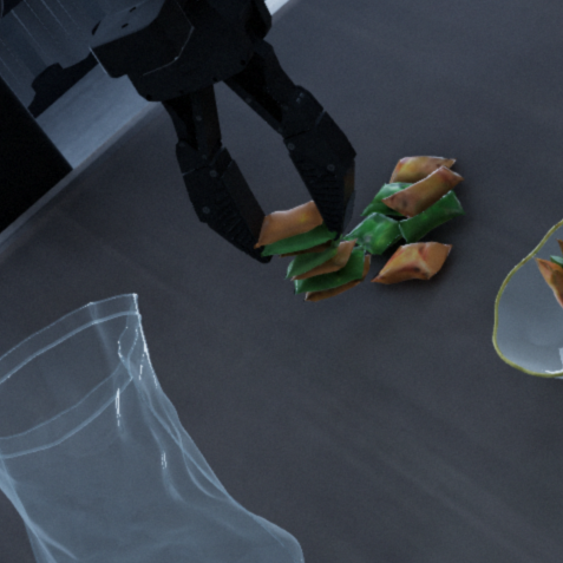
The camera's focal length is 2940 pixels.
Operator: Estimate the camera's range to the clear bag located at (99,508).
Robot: 1.57 m
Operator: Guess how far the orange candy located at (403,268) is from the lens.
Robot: 1.89 m
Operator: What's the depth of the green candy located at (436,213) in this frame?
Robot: 1.91 m
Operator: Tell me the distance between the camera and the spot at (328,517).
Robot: 1.76 m
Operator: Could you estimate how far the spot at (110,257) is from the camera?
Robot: 2.13 m
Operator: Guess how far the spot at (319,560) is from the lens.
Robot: 1.74 m
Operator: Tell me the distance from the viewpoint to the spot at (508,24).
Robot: 2.07 m
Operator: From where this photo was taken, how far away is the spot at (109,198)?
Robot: 2.20 m
